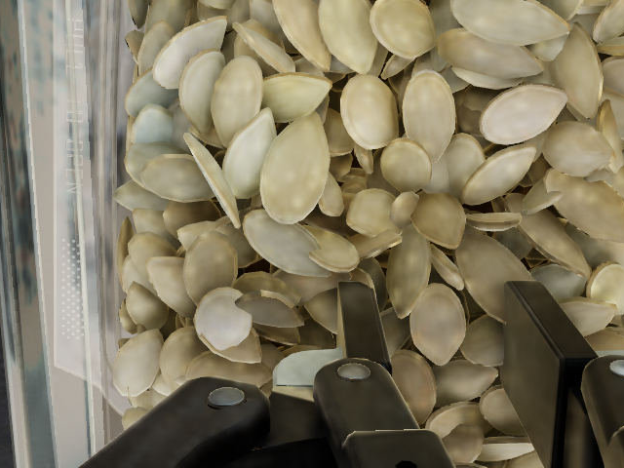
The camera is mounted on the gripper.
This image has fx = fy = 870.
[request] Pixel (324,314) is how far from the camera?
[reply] 168 mm
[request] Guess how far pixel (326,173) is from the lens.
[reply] 162 mm
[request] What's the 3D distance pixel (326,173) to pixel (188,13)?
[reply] 41 mm
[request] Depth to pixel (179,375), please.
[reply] 172 mm
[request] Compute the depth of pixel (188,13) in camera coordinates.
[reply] 168 mm
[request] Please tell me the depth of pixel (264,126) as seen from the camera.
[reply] 159 mm
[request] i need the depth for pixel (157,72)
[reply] 164 mm
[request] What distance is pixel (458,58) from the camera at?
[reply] 158 mm
